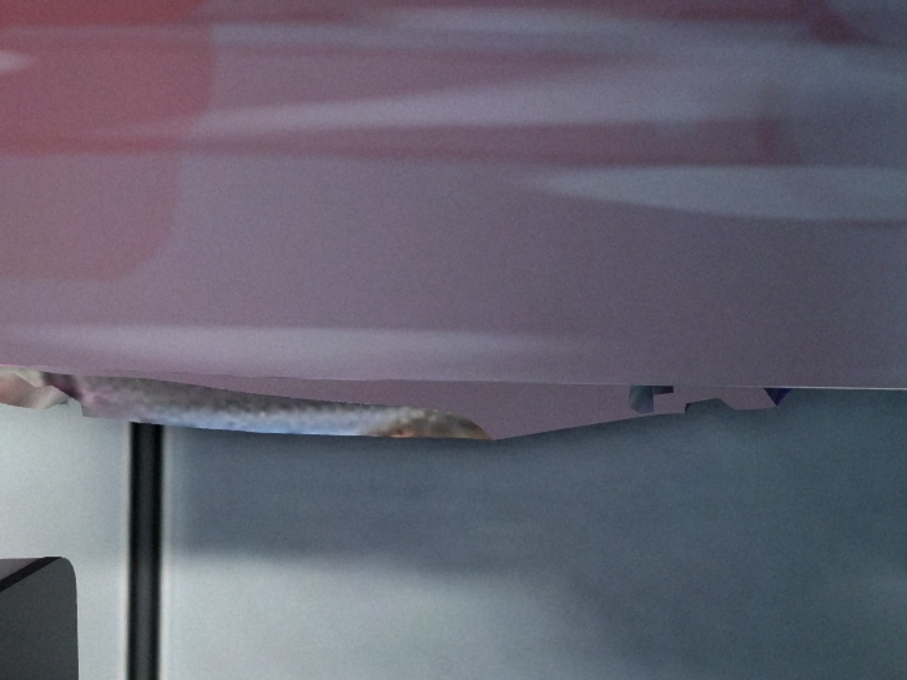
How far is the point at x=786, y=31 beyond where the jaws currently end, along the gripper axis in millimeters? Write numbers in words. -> Twenty-five millimetres
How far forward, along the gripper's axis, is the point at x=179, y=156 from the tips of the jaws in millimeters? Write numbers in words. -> Twenty-four millimetres
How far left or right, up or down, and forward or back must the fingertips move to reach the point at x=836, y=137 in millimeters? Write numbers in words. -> Right: forty-eight millimetres, then up: fifty-nine millimetres, then forward: twenty-three millimetres
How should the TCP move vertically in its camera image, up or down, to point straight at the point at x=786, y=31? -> Up
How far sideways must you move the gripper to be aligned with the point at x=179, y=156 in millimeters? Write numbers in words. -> Left: forty-four millimetres
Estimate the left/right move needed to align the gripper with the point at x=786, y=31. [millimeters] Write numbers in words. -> Right: forty-one millimetres
